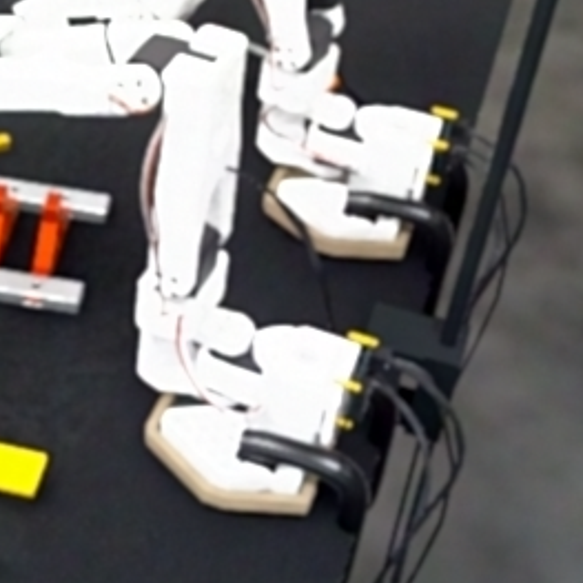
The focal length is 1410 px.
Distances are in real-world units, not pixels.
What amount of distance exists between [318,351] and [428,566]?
3.275 ft

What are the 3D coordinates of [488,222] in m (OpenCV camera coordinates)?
(0.117, -0.041, 0.852)

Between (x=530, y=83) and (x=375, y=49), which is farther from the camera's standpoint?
(x=375, y=49)

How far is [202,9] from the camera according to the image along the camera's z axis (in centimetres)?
120.2

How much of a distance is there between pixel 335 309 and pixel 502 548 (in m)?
0.910

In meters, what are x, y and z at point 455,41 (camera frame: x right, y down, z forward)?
(0.141, -0.216, 1.216)

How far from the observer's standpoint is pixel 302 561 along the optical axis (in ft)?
2.630

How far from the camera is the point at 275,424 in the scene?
0.812m

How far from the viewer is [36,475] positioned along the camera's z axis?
0.795 meters

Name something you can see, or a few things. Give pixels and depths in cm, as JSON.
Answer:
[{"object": "bar", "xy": [14, 284], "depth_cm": 91.1}]

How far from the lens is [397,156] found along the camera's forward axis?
3.149 ft

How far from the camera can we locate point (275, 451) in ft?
2.616

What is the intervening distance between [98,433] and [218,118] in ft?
0.776

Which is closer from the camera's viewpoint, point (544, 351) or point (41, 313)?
point (41, 313)

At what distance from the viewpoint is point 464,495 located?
183.4cm

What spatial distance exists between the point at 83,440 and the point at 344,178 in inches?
11.77

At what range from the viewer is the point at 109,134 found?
105.8 cm

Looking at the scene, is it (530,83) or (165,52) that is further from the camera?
(530,83)
